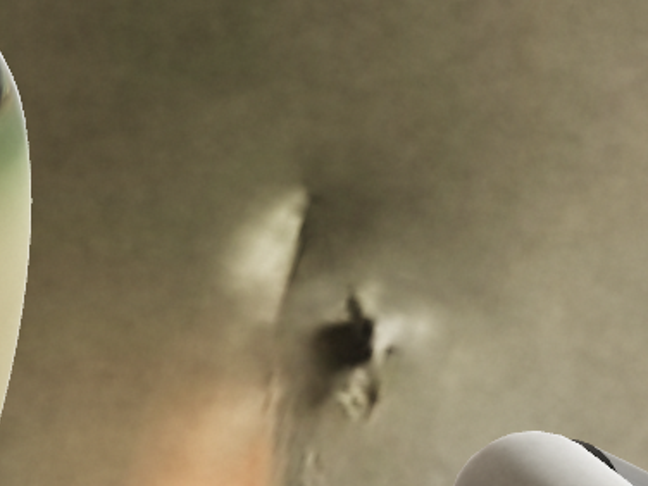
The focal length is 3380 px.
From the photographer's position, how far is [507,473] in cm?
160.8

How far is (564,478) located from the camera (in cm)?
159.7

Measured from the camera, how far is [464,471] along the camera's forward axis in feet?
5.35

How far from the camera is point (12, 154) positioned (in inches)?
101.52

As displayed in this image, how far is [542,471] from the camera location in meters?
1.60

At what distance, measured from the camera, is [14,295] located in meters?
2.67
